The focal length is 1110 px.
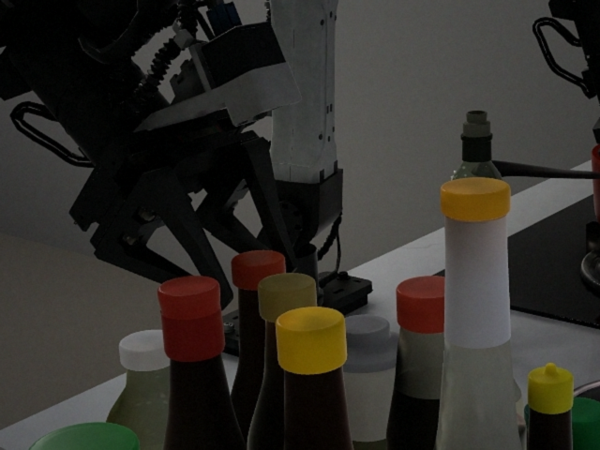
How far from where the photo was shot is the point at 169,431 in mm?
522

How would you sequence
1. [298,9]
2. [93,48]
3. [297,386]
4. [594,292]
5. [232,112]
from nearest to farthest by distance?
1. [297,386]
2. [232,112]
3. [93,48]
4. [298,9]
5. [594,292]

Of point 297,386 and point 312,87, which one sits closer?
point 297,386

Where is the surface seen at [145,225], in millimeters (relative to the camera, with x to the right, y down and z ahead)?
(-83, 0, 597)

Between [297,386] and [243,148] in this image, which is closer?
[297,386]

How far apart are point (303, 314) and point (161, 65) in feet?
0.568

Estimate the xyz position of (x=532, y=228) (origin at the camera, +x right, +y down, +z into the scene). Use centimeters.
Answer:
(29.1, 0.4, 139.1)

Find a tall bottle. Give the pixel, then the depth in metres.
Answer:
[461,422], 0.489 metres

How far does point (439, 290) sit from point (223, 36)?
0.170 meters

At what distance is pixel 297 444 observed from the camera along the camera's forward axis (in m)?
0.486

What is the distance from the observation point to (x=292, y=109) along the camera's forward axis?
3.442ft

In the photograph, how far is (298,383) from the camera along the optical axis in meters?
0.478

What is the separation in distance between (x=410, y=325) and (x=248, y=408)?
118 mm

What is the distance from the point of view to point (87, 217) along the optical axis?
0.612m

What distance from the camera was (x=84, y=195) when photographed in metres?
0.608

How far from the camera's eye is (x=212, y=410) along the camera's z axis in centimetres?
51.4

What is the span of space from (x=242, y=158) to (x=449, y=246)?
198 mm

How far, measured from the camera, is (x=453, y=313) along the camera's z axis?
481mm
